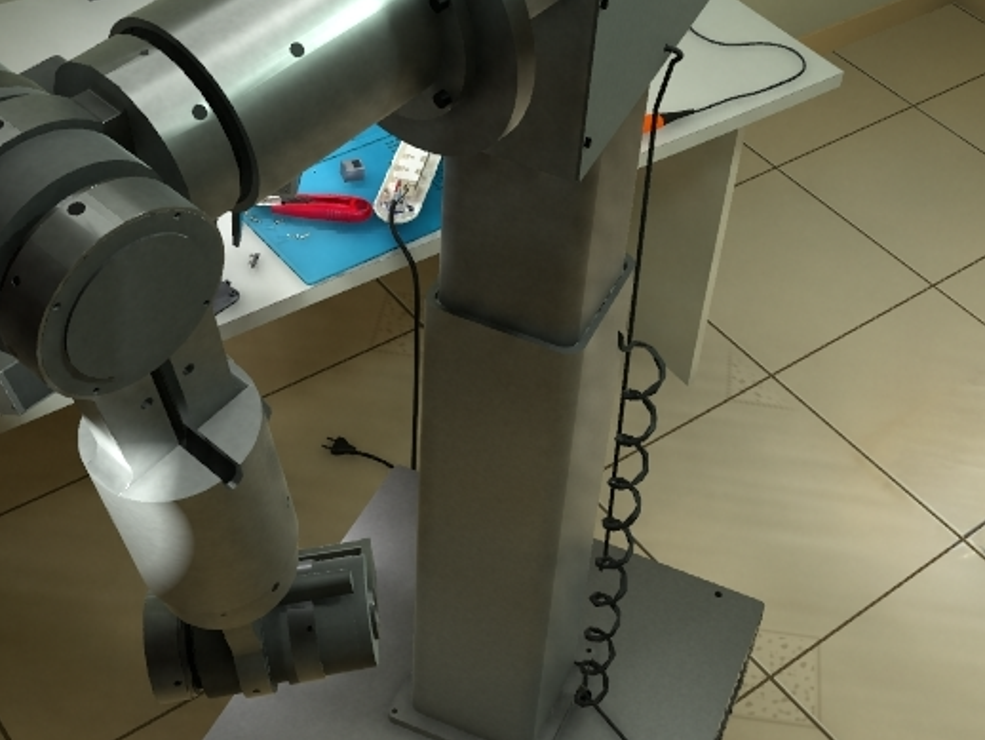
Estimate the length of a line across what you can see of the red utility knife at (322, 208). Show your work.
Actual size ≈ 11.7 cm
Endpoints: (272, 208), (372, 208)
Apparent size = 372 - 272 = 100 px
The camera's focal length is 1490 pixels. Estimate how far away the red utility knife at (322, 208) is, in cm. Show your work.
Depth = focal length × actual size / apparent size = 1490 × 11.7 / 100 = 174.3 cm
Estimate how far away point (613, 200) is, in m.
1.243
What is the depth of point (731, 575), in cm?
243.2
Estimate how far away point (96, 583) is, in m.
2.269
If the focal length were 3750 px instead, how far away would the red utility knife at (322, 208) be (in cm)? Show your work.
Depth = focal length × actual size / apparent size = 3750 × 11.7 / 100 = 438.8 cm
